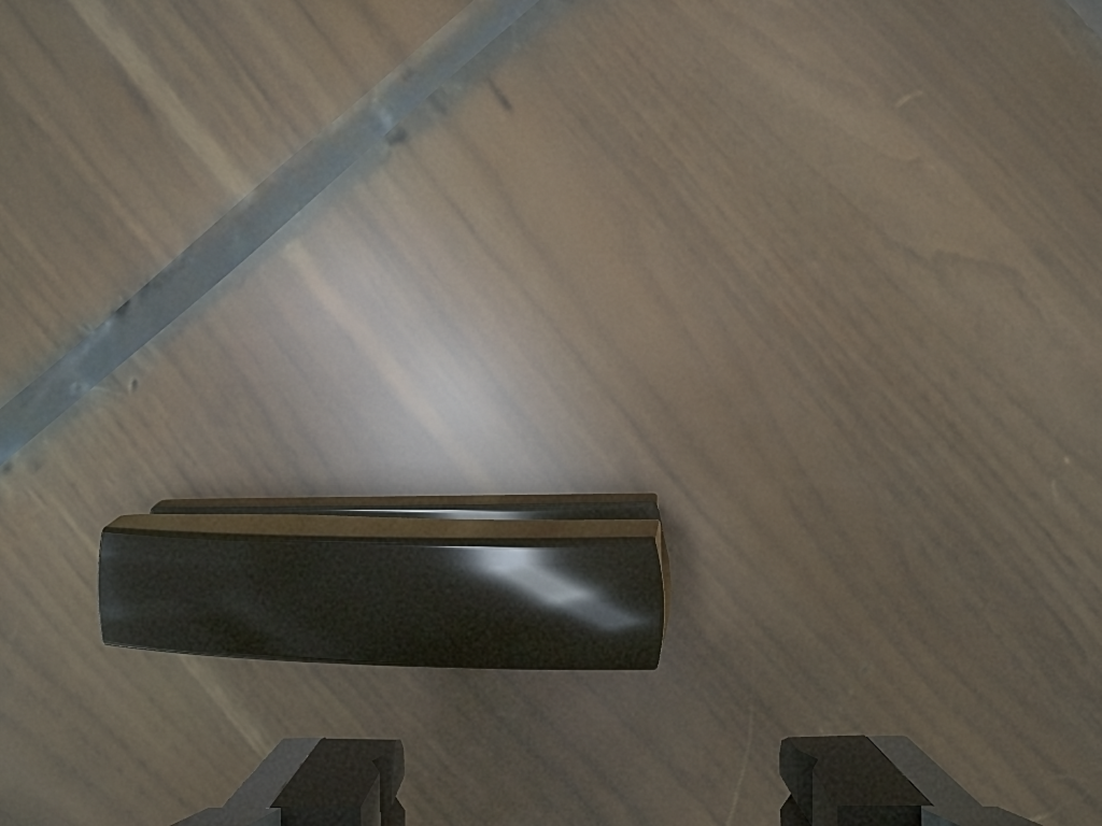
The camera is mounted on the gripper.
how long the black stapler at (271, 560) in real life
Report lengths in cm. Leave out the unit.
14.4
